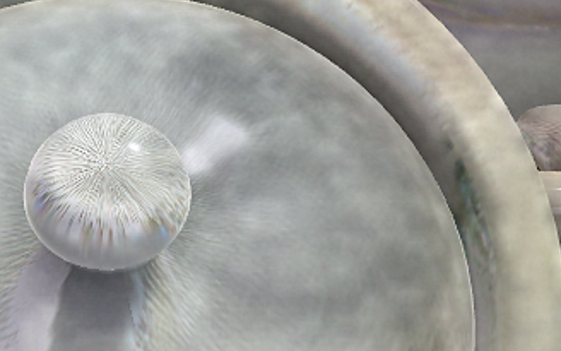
So how far away from us is the pot lid seen at (295,336) in this picture? Give it in m. Answer: In this image, the depth of the pot lid seen at (295,336) is roughly 0.235 meters.
Work out which of the spot at (517,252) and the spot at (495,57) is closer to the camera. Answer: In the comparison between the spot at (517,252) and the spot at (495,57), the closer to the camera is the spot at (517,252).
Quick check: how far is the spot at (560,206) from the pot lid seen at (295,336)? Give it in m. Answer: The vector from the spot at (560,206) to the pot lid seen at (295,336) has a length of 0.067 meters.
How far away from the viewer does the spot at (238,240) sit? Give it in m. Answer: In this image, the depth of the spot at (238,240) is roughly 0.238 meters.
Report the depth value at the spot at (286,243). Give it in m. Answer: The spot at (286,243) sits 0.241 meters from the camera.
Does the spot at (560,206) appear deeper in the image than the spot at (218,336)? (yes/no) Answer: Yes.
